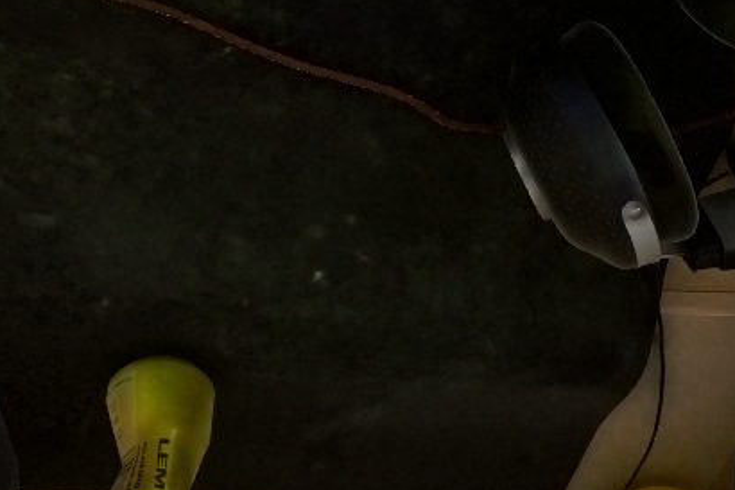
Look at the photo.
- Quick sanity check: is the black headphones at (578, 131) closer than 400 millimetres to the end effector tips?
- yes
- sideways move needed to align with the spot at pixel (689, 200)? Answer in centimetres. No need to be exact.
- right by 14 centimetres
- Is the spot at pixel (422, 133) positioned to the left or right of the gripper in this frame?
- right
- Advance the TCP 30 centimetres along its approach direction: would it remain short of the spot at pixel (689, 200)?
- no
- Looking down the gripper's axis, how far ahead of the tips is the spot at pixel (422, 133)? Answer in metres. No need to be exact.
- 0.32 metres
